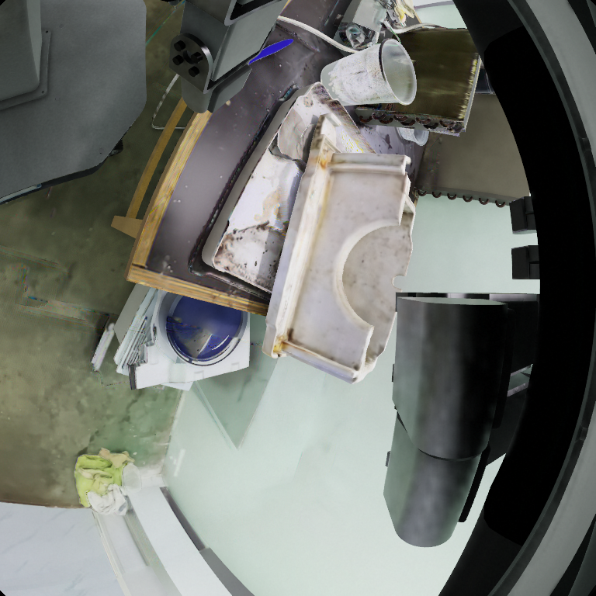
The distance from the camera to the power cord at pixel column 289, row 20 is 10.9 inches.
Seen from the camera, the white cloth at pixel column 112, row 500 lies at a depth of 36.0 inches.
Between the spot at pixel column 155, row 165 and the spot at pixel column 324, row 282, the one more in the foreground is the spot at pixel column 324, row 282.
